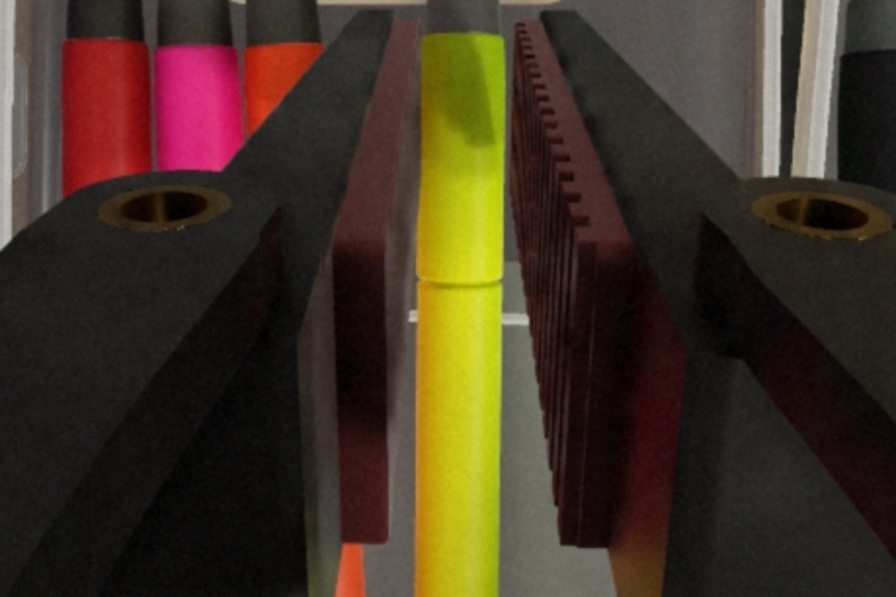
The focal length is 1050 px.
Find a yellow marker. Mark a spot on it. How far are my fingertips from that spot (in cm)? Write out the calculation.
Where the fingertips would meet: pixel (466, 110), depth ≈ 12.5 cm
Yellow marker: pixel (449, 447), depth ≈ 13.9 cm
Ahead = object depth - fingertip depth = 13.9 - 12.5 = 1.4 cm
Right of the fingertips ≈ -0.2 cm
Down from the fingertips ≈ 4.3 cm
Distance = √(ahead² + right² + down²) = √(1.4² + (-0.2)² + 4.3²) = 4.5 cm
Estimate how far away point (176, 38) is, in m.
0.138
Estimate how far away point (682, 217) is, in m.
0.061
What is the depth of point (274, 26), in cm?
13.7
